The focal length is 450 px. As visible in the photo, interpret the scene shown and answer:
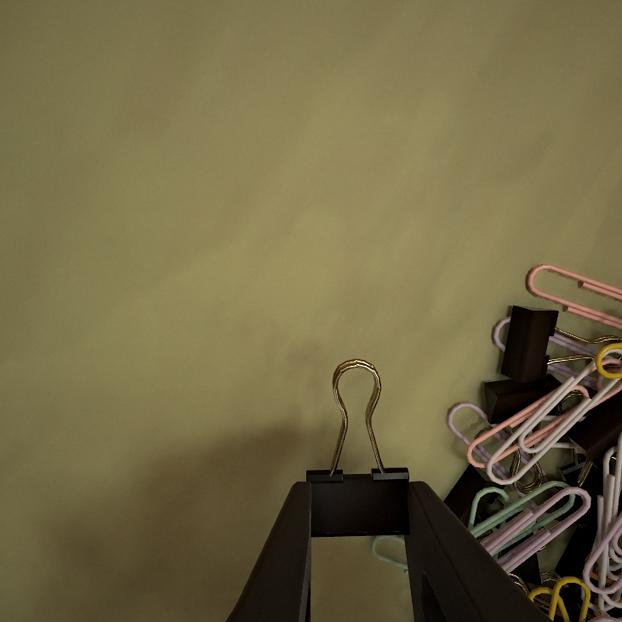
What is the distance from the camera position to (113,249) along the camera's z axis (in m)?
0.12

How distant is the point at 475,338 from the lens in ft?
0.42

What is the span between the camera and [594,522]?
0.12 metres

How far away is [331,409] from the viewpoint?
0.13 meters

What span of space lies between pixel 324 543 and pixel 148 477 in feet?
0.19

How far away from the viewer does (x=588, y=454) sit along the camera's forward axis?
0.12 metres

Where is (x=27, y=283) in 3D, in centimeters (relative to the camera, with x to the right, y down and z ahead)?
(-7.9, -0.8, 12.5)

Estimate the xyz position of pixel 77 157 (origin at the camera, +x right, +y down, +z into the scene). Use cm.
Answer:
(-6.2, -4.1, 11.9)

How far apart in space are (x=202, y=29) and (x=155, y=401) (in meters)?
0.10

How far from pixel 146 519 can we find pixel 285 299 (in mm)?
81

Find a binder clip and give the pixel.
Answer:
[345, 494]

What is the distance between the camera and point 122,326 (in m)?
0.13

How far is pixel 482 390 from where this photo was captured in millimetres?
132

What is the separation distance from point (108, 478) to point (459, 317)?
0.378 feet

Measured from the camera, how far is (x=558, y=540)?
0.464 feet
